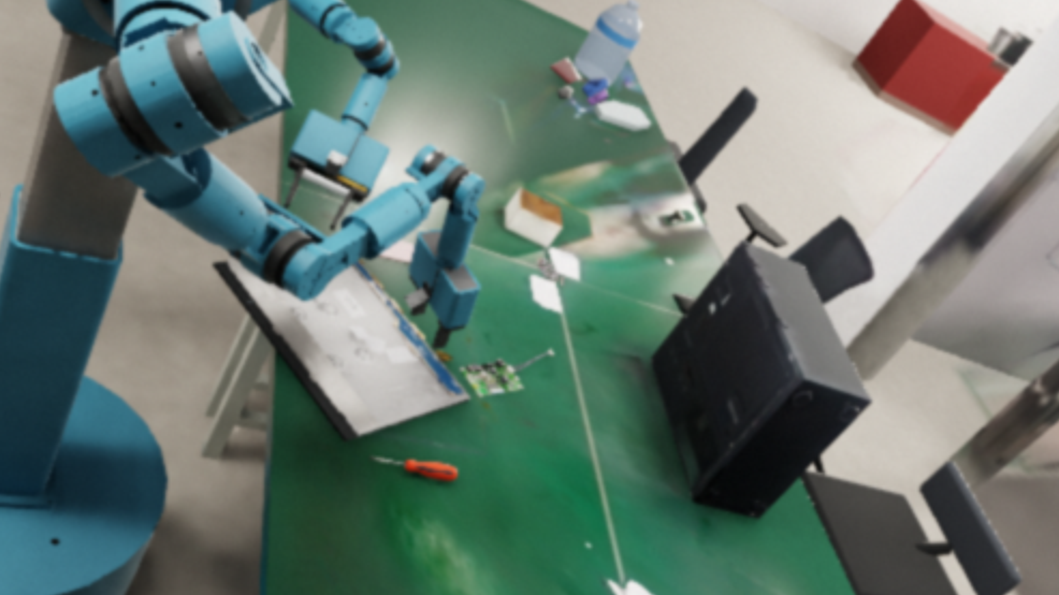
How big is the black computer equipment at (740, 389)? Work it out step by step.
Physical size ≈ 41.7 cm
Endpoints: (678, 455), (822, 305)
Size in the image = sqrt((822 - 678)^2 + (455 - 305)^2) = 208 px
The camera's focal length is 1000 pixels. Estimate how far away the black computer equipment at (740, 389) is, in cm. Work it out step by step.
Depth = focal length * physical size / size in the image = 1000 * 41.7 / 208 = 200.5 cm
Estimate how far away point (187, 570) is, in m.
2.114
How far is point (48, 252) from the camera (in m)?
1.391
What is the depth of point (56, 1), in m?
1.143
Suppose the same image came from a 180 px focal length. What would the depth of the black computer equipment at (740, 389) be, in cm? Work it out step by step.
Depth = focal length * physical size / size in the image = 180 * 41.7 / 208 = 36.1 cm
